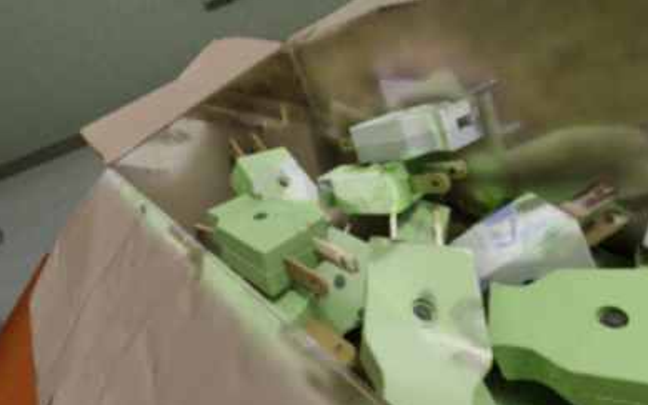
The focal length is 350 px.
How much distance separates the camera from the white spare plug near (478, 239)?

116 mm.

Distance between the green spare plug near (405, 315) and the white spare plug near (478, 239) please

41 mm.

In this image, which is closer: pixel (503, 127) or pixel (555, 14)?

Pixel (555, 14).

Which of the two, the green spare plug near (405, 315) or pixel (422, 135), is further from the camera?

Pixel (422, 135).

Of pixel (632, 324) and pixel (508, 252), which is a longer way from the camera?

Pixel (508, 252).

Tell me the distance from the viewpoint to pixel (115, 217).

106 mm.

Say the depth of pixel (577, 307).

93 mm.

